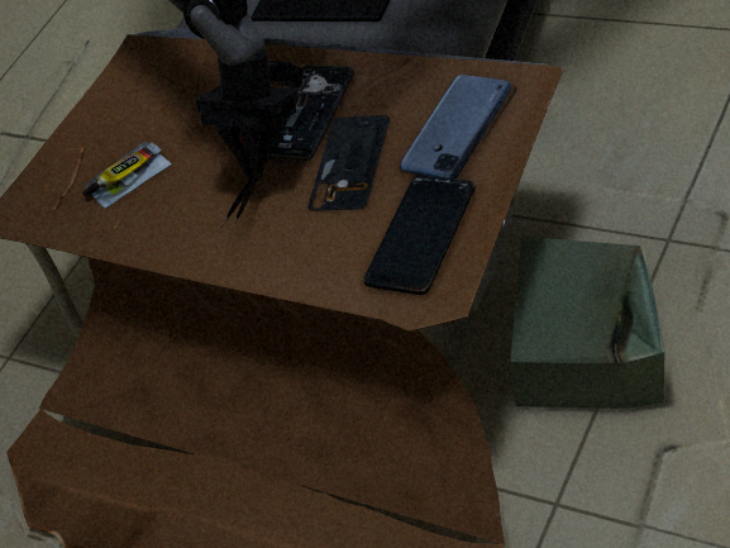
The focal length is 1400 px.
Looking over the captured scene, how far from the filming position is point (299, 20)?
1959 millimetres

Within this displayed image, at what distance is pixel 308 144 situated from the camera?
167.4cm

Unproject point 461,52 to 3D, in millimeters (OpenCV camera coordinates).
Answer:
(127, -294, 1869)

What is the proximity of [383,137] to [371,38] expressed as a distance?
29.7 cm

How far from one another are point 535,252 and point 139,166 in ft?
1.63

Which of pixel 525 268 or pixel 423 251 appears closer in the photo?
pixel 423 251

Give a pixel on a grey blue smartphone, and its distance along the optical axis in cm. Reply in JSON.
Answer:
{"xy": [447, 133], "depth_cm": 162.4}

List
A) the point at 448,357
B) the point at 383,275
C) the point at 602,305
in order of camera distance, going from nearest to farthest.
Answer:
1. the point at 383,275
2. the point at 602,305
3. the point at 448,357

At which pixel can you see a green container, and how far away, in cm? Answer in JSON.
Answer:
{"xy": [596, 357], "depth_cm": 157.4}

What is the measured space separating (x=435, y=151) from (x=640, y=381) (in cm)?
34.6

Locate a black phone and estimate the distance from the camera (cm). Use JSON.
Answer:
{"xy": [424, 208], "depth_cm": 155.5}

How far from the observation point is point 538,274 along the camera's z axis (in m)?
1.67

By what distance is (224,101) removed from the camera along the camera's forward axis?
5.121 ft

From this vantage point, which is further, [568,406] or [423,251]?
[568,406]

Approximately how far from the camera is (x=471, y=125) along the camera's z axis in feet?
5.32

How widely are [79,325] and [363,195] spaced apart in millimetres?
475

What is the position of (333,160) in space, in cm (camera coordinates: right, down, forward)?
(-3.7, -13.4, 165.4)

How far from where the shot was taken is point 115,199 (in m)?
1.71

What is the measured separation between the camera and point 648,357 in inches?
61.32

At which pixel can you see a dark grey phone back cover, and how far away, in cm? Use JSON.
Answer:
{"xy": [361, 160], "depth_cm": 164.2}

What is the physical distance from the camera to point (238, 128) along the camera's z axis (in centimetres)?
158.4
